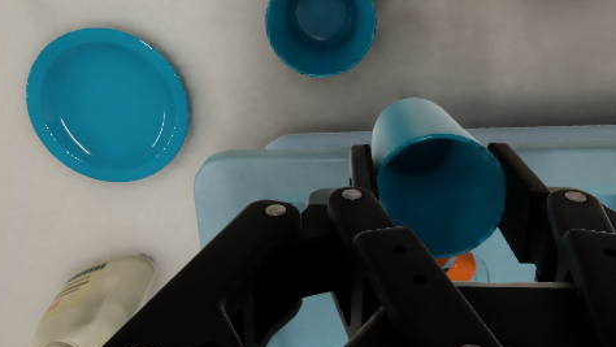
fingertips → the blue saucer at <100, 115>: 8.7 in
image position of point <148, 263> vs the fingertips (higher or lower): Lower
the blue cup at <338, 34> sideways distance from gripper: Left: 1.1 in
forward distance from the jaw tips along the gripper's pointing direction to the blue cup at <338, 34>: 5.4 in
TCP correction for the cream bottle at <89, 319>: Left: 6.8 in, down: 5.3 in
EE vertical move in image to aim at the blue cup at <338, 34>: Up
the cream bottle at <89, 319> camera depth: 11.5 in
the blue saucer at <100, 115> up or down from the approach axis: Down
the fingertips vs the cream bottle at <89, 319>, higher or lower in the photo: Higher
